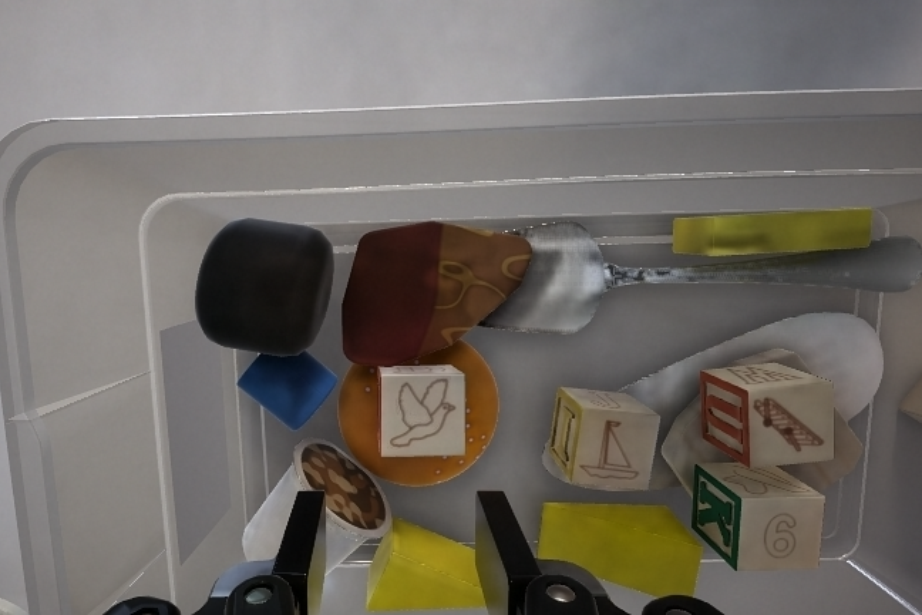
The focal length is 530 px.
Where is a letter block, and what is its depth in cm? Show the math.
Position in the image: (591, 454)
Edges: (552, 431), (655, 445)
Size in pixels = √((655 - 552)² + (445 - 431)²) = 104 px
Physical size ≈ 4.1 cm
Depth = focal length × physical size / size in pixels = 530 × 4.1 / 104 = 20.9 cm
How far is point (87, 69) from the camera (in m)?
0.225
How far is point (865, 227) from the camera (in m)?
0.193
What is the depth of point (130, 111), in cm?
22.7
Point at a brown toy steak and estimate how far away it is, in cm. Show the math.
Position in the image: (401, 288)
Edges: (347, 284), (493, 309)
Size in pixels = √((493 - 347)² + (309 - 284)²) = 148 px
Physical size ≈ 6.0 cm
Depth = focal length × physical size / size in pixels = 530 × 6.0 / 148 = 21.5 cm
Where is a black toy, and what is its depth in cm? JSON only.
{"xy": [272, 303], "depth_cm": 17.9}
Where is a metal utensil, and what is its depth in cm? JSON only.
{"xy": [559, 301], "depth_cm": 22.5}
